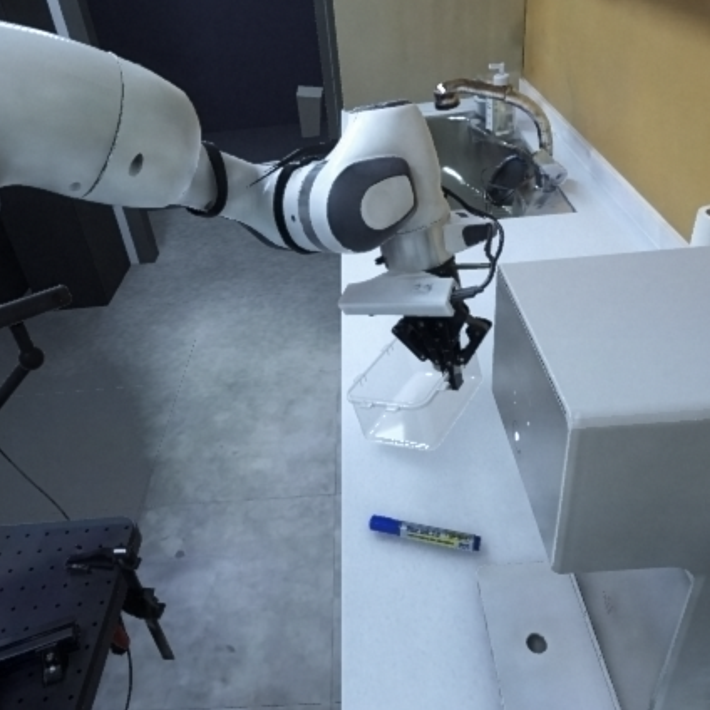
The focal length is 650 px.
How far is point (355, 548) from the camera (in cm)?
74.1
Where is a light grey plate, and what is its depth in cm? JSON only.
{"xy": [521, 600], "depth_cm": 64.3}
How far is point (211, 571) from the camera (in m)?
1.735
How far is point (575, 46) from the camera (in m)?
1.648
